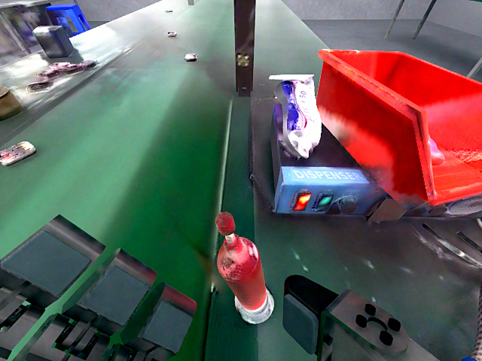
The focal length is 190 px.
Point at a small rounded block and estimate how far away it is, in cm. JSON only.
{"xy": [22, 147], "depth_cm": 35.1}
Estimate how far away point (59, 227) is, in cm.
8.2
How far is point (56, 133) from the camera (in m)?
0.401
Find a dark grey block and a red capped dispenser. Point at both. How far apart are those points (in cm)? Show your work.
Dark grey block: pixel (59, 45), depth ≈ 71.1 cm
Red capped dispenser: pixel (257, 293), depth ≈ 13.8 cm
Gap across the image ≈ 88.8 cm
Depth gap = 71.1 - 13.8 = 57.3 cm
Distance = √(gap across the image² + depth gap²) = √(88.8² + 57.3²) = 105.7 cm
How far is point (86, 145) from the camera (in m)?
0.373
